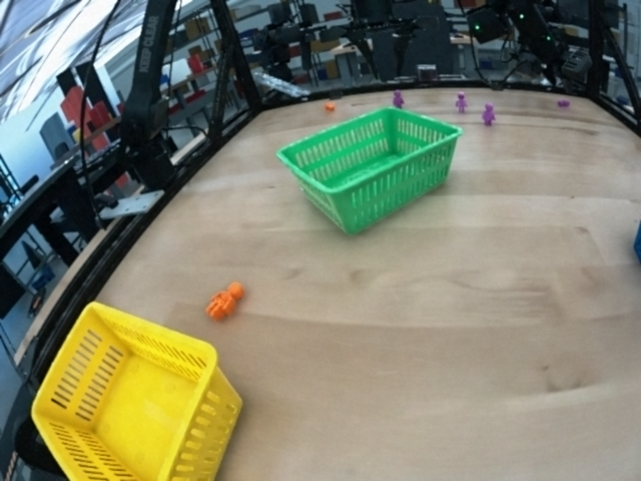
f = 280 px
> What is the range offset of the surface at x=333, y=88 behind the surface at x=310, y=257 (mm)? Reply in plain English.
The offset in depth of the surface at x=333, y=88 relative to the surface at x=310, y=257 is 354 millimeters.
> Range to the yellow basket @ x=145, y=434 (mm)? Reply in plain English.
Measured from the camera, the yellow basket @ x=145, y=434 is 137 millimeters away.
> Where along the depth axis is the green basket @ x=398, y=171, counting from the camera (mm)? Reply in plain English.
From the lens, the green basket @ x=398, y=171 is about 214 millimeters away.
